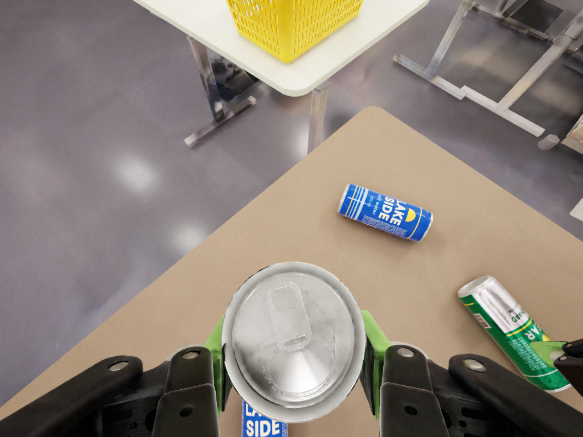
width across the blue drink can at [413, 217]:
5.2 centimetres
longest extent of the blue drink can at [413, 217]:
13.3 centimetres
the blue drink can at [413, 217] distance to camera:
37.0 centimetres
